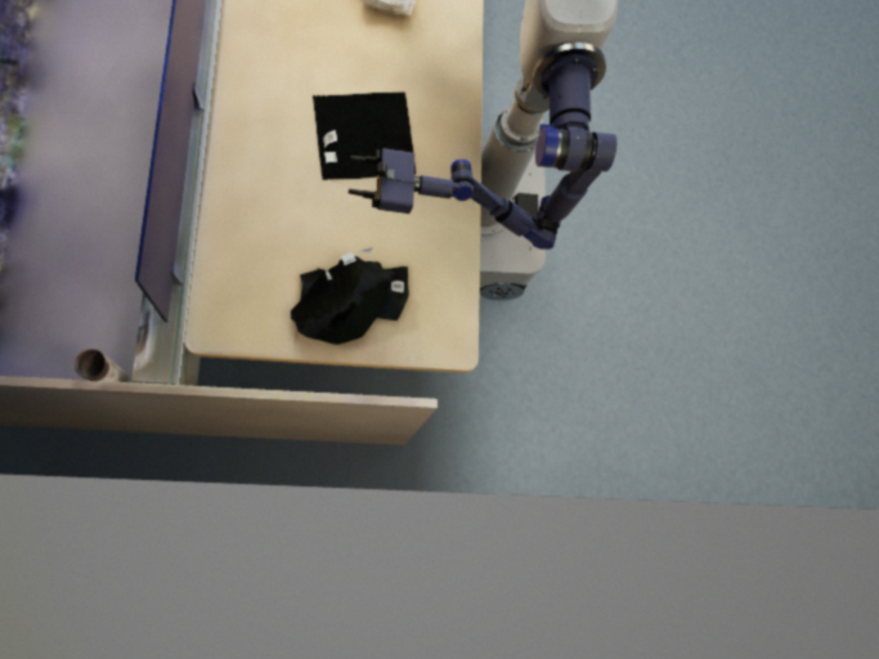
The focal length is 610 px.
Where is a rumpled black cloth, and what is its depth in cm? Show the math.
Location: (398, 300)
Edges: (390, 320), (400, 266)
Size in the image = sqrt((400 - 390)^2 + (320 - 266)^2) = 55 px
Actual size: about 17.8 cm
Distance = focal length * actual size / size in the image = 610 * 17.8 / 55 = 197.4 cm
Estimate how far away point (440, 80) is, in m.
2.061
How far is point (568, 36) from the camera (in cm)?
138.2
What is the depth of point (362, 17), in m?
2.087
